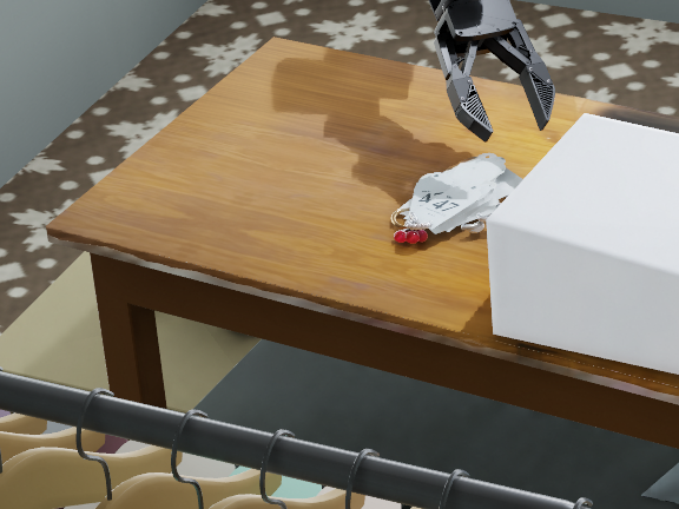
**Work out how far the point at (541, 397) is from the white box at (645, 271). Answer in feet. Number only.**
0.8

**What's the range from the camera to the white tag at (455, 198) (feet)? Number only.**
8.5

**I'd like the distance from the camera to the white box at (645, 271). Answer in feet. Number only.**
7.4

**Is the point at (674, 351) in front of the point at (250, 156), as seen from the camera?**
yes

**Depth estimate for the point at (109, 191), please. Answer in feet. Number only.**
8.9

**The point at (541, 397) — depth (feet)? Number only.**
8.0

